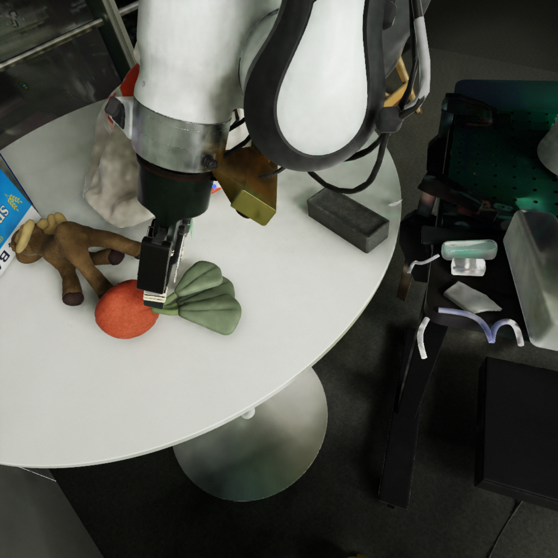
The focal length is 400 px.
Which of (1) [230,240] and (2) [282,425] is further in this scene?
(2) [282,425]

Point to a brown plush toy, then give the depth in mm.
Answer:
[57, 236], 556 mm

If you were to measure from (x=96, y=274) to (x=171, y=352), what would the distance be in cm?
16.5

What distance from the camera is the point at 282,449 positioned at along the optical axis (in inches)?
56.92

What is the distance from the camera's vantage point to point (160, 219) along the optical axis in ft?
1.309

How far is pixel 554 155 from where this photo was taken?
559mm

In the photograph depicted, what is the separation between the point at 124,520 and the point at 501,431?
4.191 feet

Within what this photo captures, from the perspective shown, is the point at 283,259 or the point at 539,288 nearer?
the point at 539,288

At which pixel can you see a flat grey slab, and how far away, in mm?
[459,293], 474 mm

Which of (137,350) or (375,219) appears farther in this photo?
(375,219)

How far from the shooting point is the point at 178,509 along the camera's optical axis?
54.38 inches

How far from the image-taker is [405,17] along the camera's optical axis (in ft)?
6.143

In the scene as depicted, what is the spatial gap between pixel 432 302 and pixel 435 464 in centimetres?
112.0

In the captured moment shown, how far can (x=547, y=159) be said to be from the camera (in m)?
0.570

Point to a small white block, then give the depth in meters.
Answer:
(472, 265), 0.489 meters

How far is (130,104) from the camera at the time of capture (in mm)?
359

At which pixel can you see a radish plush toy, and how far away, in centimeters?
[205,307], 52.1 centimeters

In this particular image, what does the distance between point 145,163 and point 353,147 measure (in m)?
0.199

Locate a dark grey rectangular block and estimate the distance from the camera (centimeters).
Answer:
(354, 225), 56.8 centimeters

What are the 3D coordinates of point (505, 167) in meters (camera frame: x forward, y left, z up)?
(0.596, -0.338, 0.167)

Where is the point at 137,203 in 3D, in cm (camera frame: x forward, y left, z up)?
(62.0, 22.0, 11.7)

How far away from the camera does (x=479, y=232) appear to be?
53.5 cm
